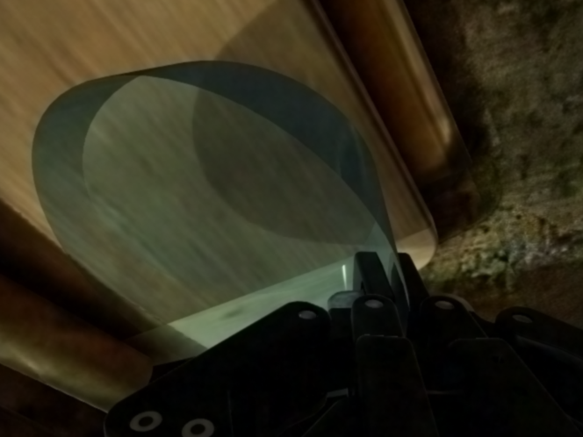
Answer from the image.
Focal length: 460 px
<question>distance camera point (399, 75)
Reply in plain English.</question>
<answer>Approximately 20.3 cm.</answer>
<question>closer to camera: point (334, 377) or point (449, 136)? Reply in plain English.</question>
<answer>The nearer one is point (334, 377).</answer>
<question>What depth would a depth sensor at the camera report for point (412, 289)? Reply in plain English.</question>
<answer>It's roughly 13.5 cm from the lens.</answer>
